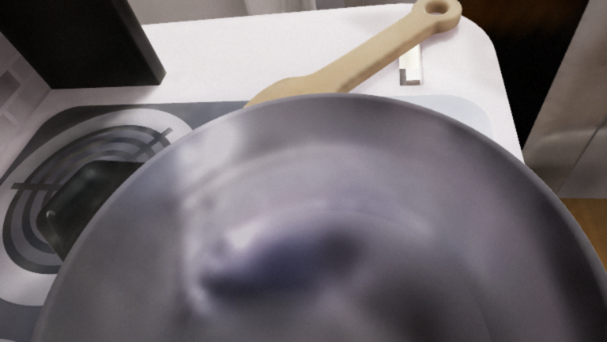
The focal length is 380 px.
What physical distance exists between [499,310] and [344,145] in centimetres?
7.1

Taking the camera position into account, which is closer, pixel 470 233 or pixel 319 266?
pixel 470 233

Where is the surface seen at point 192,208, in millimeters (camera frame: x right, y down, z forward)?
(-38, 13, 130)

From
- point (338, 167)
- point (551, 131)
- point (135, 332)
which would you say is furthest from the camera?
point (551, 131)

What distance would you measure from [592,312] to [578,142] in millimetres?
823

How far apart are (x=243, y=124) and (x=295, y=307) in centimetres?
6.7

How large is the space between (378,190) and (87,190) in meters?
0.099

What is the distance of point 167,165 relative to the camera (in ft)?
0.377

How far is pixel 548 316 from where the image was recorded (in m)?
0.089

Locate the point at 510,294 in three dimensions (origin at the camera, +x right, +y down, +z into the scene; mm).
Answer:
(60, 36, 109)

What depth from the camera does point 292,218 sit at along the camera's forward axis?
156 mm

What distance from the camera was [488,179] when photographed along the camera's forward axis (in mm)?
100

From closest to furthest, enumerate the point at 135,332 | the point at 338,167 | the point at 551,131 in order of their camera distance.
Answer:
the point at 135,332 < the point at 338,167 < the point at 551,131

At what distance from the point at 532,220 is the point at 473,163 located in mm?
20

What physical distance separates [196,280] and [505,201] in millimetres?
109

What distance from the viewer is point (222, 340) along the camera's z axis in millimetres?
132

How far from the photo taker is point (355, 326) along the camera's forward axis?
0.127 meters

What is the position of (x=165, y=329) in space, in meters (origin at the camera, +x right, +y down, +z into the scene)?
(-0.048, 0.055, 0.130)

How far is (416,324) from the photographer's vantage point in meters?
0.124

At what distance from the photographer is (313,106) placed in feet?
0.389

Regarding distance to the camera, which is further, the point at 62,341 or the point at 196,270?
the point at 196,270

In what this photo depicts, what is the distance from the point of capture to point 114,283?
0.108 metres
